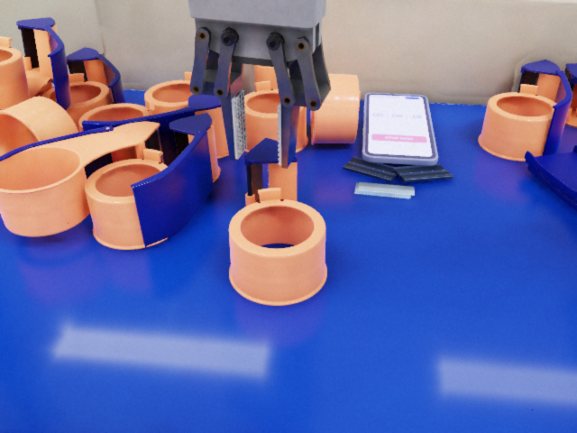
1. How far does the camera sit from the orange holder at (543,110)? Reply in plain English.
The distance from the camera to the orange holder at (543,110) is 0.637 metres.
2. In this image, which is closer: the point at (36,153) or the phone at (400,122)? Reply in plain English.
Of the point at (36,153) and the phone at (400,122), the lower depth value goes to the point at (36,153).
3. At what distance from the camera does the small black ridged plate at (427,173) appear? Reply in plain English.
Judging by eye, the small black ridged plate at (427,173) is 0.583 metres from the camera.
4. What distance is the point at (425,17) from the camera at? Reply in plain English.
The distance from the camera to the point at (425,17) is 0.685 metres.
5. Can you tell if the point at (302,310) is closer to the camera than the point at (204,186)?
yes
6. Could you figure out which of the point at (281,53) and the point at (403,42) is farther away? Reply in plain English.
Between the point at (281,53) and the point at (403,42), the greater distance from the camera belongs to the point at (403,42).
